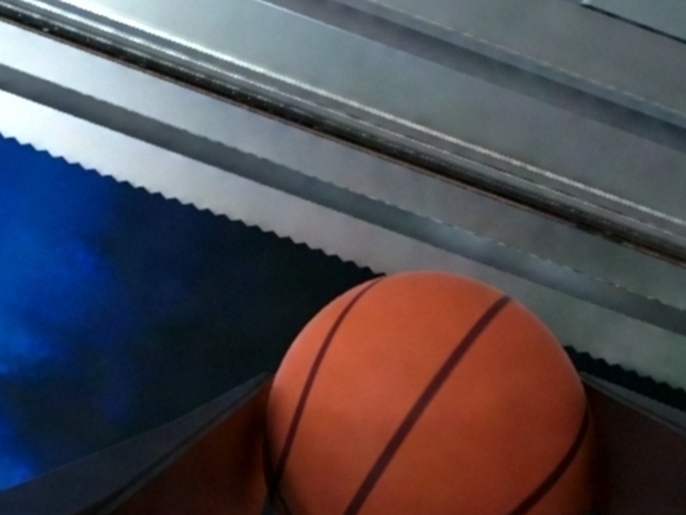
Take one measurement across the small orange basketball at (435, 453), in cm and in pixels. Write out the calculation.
True size ≈ 5.5 cm
Edge pixels: (263, 453), (595, 453)
Size in the image = 595 − 263 = 332 px
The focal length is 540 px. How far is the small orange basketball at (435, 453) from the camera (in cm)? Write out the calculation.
Depth = focal length × true size / size in the image = 540 × 5.5 / 332 = 8.9 cm
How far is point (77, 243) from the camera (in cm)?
19.6
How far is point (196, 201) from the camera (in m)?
0.197
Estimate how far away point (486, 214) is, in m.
0.199
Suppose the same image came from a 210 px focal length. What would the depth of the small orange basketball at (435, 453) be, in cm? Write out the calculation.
Depth = focal length × true size / size in the image = 210 × 5.5 / 332 = 3.5 cm
